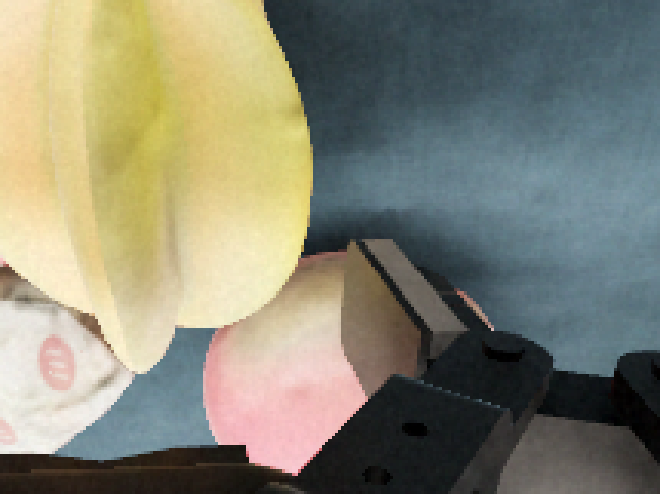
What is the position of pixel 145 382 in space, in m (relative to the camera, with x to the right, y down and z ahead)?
(-0.061, 0.045, 0.267)

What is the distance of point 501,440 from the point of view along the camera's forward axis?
0.092m

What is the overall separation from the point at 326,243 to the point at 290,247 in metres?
0.066

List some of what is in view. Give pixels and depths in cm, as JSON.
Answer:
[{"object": "yellow fruit", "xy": [99, 151], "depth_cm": 11.6}]

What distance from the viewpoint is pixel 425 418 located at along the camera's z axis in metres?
0.087

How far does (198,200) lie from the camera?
0.482 ft

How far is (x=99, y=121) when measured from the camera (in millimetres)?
115

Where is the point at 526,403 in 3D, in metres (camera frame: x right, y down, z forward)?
(0.021, 0.018, 0.101)

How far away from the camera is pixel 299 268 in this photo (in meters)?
0.200

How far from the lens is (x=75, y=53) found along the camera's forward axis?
11.3 cm

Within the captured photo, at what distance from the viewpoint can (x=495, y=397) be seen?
4.00 inches

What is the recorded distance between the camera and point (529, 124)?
196mm
